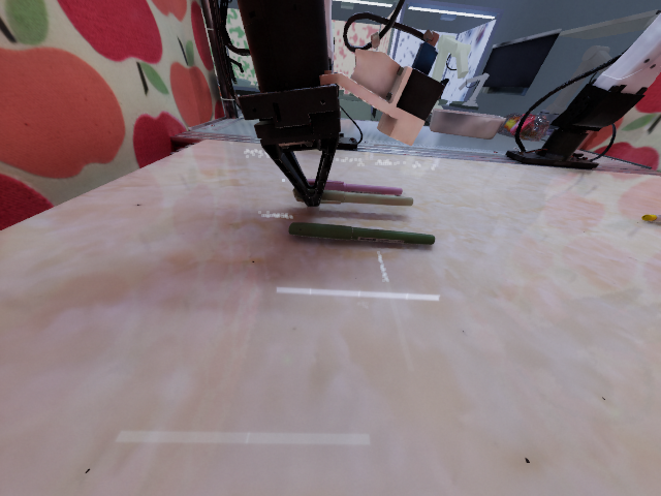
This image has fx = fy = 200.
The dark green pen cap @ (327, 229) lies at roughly 17.9 cm from the camera.
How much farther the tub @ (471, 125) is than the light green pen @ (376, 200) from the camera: 47.4 cm.
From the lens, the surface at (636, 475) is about 8.1 cm away.
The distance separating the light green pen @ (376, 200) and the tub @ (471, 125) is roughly 75.4 cm.
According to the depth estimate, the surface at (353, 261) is 16.7 cm from the camera.
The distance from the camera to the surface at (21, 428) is 7.8 cm.
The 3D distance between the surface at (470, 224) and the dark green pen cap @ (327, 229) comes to 17.5 cm.
